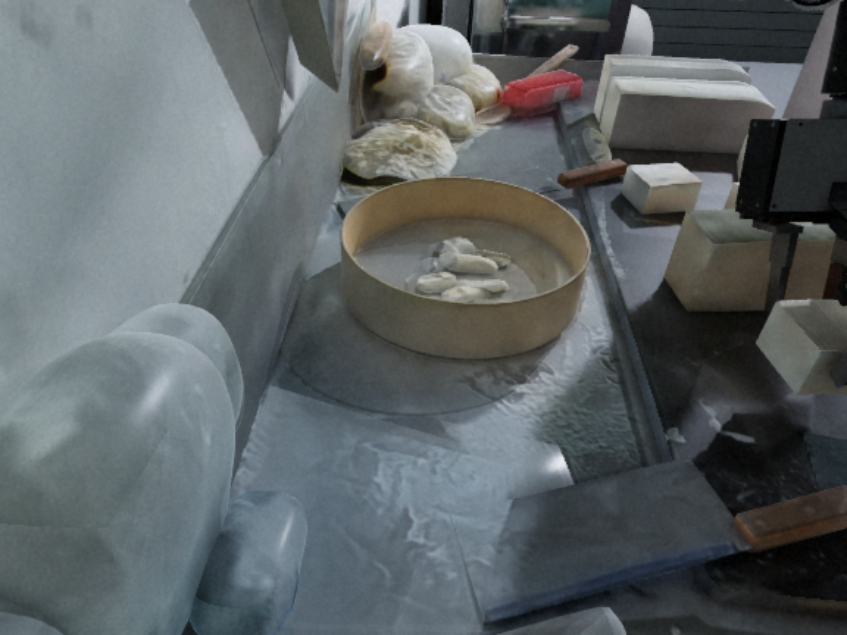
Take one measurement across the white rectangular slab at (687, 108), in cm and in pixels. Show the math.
Real span: about 12.4 cm
Opposite edges: (685, 151), (689, 79)
Span in pixels = sqrt((689 - 685)^2 + (151 - 79)^2) = 72 px
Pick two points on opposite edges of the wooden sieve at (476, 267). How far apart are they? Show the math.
Real span: about 30.5 cm
Opposite edges: (341, 267), (586, 267)
Span in pixels = 586 - 341 = 245 px
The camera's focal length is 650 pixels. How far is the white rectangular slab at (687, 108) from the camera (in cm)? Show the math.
Distance = focal length * real span / span in pixels = 650 * 12.4 / 72 = 111.9 cm
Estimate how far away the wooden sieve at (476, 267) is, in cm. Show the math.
Distance = focal length * real span / span in pixels = 650 * 30.5 / 245 = 80.9 cm
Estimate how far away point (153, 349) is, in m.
0.260
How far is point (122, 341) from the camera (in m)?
0.262
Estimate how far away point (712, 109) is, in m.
1.066
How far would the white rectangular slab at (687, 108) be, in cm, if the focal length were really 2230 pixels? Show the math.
Distance = focal length * real span / span in pixels = 2230 * 12.4 / 72 = 384.1 cm
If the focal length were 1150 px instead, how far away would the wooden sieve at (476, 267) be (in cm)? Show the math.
Distance = focal length * real span / span in pixels = 1150 * 30.5 / 245 = 143.2 cm
